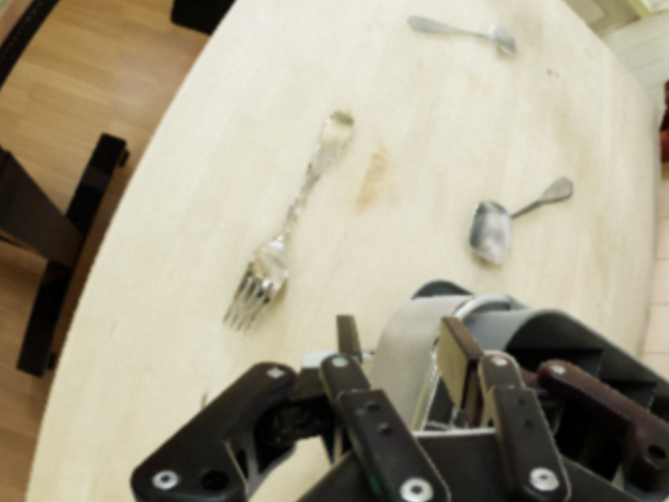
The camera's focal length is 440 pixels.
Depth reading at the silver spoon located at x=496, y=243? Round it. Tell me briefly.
Somewhere near 15 inches.

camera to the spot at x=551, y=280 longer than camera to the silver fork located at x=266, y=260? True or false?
True.

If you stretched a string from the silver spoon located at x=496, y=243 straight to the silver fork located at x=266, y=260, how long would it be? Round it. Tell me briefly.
Around 8 inches.

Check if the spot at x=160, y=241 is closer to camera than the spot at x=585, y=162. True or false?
True.

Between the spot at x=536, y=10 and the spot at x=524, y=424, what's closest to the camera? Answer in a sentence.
The spot at x=524, y=424 is the nearer one.

